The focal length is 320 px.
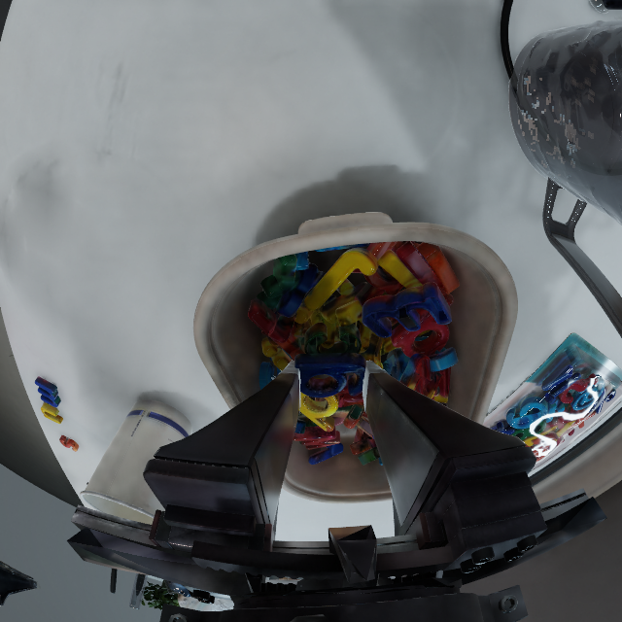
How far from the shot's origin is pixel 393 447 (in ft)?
0.329

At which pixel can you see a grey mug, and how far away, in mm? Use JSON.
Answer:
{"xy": [561, 62], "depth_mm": 56}

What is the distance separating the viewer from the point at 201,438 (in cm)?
7.6

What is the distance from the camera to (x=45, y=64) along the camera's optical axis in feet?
0.267

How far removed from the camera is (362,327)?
0.140 metres

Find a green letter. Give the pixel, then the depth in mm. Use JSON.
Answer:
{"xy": [315, 330], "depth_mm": 129}

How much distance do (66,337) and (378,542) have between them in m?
0.224

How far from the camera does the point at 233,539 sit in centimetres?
6.6

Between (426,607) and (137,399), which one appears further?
(137,399)

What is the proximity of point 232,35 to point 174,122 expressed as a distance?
42mm

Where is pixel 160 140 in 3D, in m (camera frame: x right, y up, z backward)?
(-0.062, 0.070, -0.111)

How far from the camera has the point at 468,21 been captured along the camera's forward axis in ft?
0.250

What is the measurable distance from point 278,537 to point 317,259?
0.483 meters

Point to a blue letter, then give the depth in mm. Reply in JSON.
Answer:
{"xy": [347, 361], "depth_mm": 132}

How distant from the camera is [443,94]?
0.315 ft

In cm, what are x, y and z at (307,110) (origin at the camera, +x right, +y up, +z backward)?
(-0.1, 7.4, -10.4)

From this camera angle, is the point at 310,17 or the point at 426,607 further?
the point at 310,17

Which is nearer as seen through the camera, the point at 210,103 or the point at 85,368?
the point at 210,103

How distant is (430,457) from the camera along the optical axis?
7.4 centimetres

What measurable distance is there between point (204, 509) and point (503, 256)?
0.516 feet
